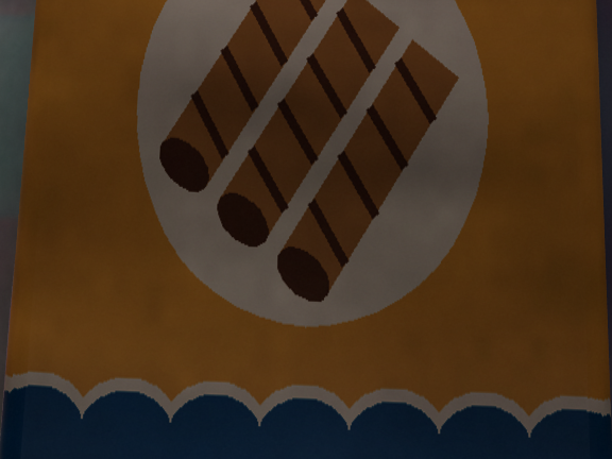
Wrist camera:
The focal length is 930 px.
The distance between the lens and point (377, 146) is 13.6 cm.
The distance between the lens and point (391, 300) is 13.2 cm.
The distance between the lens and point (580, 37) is 13.9 cm.
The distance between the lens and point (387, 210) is 13.4 cm.
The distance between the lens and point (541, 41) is 13.8 cm.
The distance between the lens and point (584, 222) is 13.4 cm.
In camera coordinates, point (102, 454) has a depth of 12.8 cm.
